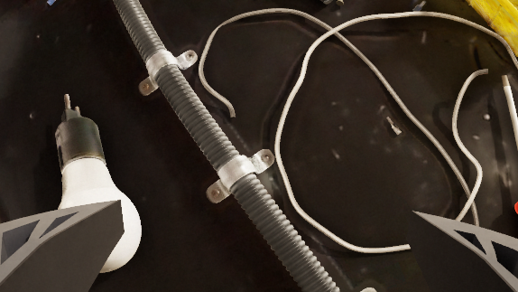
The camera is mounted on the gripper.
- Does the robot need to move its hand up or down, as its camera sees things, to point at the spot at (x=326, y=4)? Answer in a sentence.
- The gripper, to aim squarely at the spot at (x=326, y=4), must move in the image up.
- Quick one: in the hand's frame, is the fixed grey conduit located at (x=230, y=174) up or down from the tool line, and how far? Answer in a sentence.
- The gripper's vertical error to the fixed grey conduit located at (x=230, y=174), expressed in its own frame, is 3.4 cm down.
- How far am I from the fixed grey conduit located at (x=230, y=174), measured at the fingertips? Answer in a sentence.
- Measured at the fingertips, my distance to the fixed grey conduit located at (x=230, y=174) is 14.2 cm.
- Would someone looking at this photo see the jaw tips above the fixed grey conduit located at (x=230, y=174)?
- No.
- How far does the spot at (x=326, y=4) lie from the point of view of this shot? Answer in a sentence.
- The z-distance from the camera to the spot at (x=326, y=4) is 31.6 cm.
